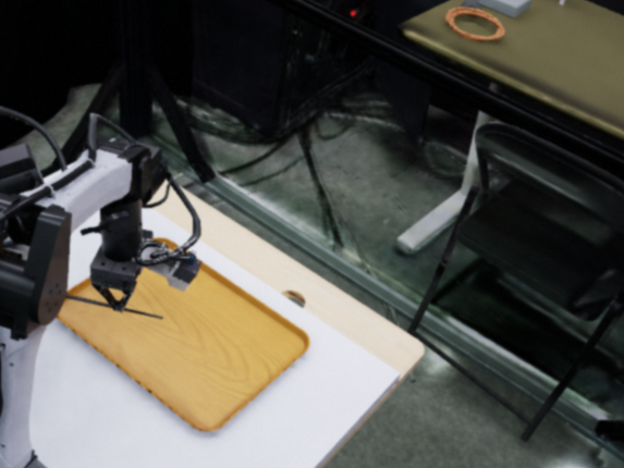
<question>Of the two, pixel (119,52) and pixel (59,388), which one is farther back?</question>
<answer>Pixel (119,52)</answer>
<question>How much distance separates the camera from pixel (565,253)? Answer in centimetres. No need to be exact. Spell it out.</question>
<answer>One hundred ninety-two centimetres</answer>
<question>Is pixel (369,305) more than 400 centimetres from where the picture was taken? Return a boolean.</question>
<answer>False</answer>
